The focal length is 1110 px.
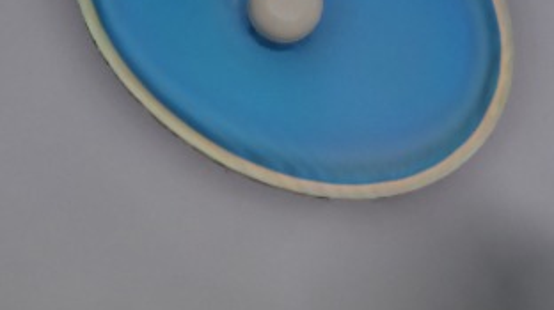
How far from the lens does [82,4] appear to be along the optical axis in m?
0.19

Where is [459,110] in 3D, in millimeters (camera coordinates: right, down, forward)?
(32, -8, 200)

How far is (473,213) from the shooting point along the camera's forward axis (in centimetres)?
20.4

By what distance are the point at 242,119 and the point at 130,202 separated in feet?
0.08

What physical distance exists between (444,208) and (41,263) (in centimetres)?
7.3

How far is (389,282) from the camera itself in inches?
7.90

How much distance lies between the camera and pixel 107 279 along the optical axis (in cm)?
19.5

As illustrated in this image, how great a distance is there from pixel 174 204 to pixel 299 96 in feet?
0.10

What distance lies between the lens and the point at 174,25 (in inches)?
7.70

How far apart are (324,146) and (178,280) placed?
0.116 ft

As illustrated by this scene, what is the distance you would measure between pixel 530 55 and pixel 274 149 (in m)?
0.05

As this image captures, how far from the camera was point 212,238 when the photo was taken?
0.20m

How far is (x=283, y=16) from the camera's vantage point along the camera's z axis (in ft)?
0.61

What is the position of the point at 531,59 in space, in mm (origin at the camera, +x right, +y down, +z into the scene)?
(47, -18, 208)

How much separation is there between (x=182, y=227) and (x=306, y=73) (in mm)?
35

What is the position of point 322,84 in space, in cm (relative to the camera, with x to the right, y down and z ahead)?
(0.8, -1.3, 19.8)

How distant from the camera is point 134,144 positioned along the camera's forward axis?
7.78 inches

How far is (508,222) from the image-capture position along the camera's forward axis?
20.4cm
